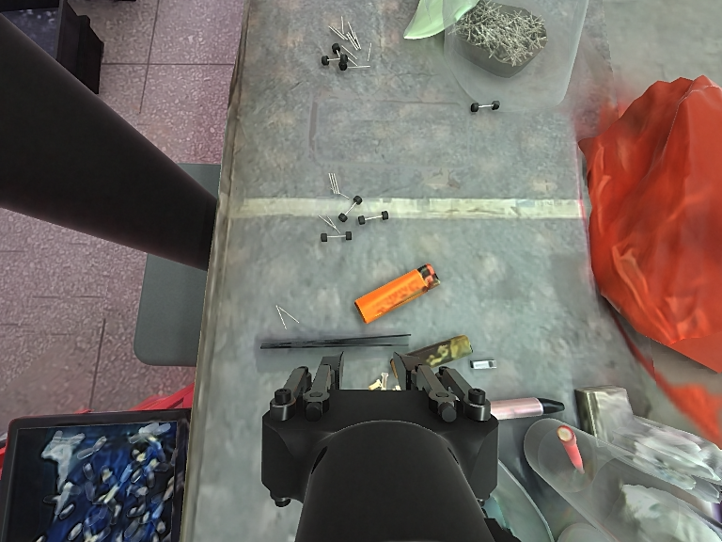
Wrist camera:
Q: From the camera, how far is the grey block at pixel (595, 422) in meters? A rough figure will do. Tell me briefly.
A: Somewhere near 0.24 m.
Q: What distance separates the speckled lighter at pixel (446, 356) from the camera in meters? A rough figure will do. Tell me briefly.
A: Maybe 0.25 m.
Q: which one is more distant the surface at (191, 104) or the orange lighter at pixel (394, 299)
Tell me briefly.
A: The surface at (191, 104) lies farther out.
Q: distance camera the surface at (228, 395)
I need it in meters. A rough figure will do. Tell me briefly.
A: About 0.26 m.
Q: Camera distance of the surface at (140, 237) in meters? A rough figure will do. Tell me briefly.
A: 0.34 m or so.
